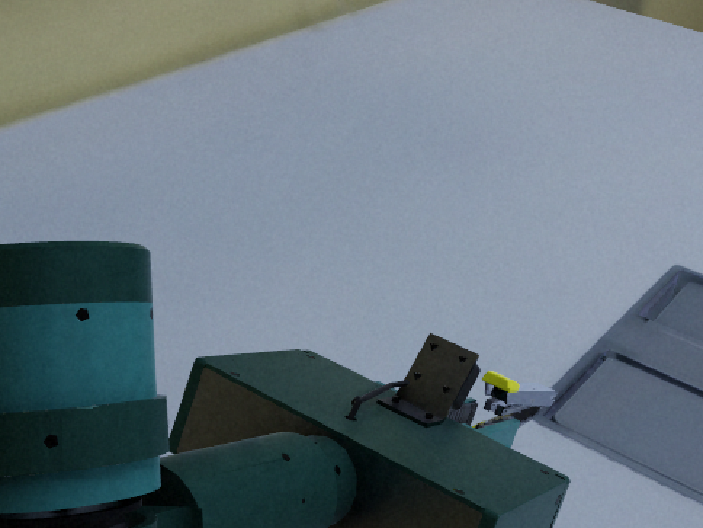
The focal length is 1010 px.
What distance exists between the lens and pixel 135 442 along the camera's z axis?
278 mm

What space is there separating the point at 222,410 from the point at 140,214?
23.95 inches

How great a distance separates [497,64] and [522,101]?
135 mm

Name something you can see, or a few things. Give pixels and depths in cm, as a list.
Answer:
- grey cable tray cover (668, 416): 78.9 cm

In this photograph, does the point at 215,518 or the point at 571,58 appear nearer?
the point at 215,518

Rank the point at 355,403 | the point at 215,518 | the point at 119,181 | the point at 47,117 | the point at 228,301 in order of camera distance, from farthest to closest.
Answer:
the point at 47,117, the point at 119,181, the point at 228,301, the point at 355,403, the point at 215,518

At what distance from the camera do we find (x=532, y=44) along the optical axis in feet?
5.05

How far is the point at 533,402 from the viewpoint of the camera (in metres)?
0.59

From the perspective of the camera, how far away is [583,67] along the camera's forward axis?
4.815 ft

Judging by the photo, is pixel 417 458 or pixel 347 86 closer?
pixel 417 458

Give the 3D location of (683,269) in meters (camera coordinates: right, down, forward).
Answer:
(0.330, 0.006, 0.981)

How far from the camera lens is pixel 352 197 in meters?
1.07

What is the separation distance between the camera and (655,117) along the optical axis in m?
1.32

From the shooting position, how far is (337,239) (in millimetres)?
993

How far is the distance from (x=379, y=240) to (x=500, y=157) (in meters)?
0.26

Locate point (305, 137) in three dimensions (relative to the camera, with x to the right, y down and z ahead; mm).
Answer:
(-52, -148, 1190)

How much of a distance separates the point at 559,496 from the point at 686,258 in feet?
2.07

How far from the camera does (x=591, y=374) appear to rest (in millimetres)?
831
